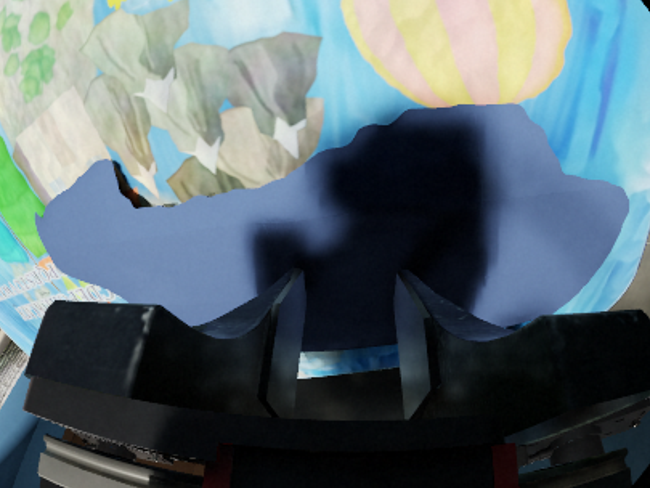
Operator: More than 100 mm between the camera and the spot at pixel column 214, row 172?
Robot: yep
Operator: Work out whether the spot at pixel column 2, row 58 or the spot at pixel column 599, row 297 is the more distant one.
Robot: spot at pixel column 599, row 297
Operator: What's the distance between the spot at pixel column 214, row 172 and the spot at pixel column 85, row 34? Measure in millimetres.
Robot: 90
Operator: As seen in the photo, which lies farther from the camera: the spot at pixel column 162, row 127 or the spot at pixel column 408, row 23?
Robot: spot at pixel column 162, row 127
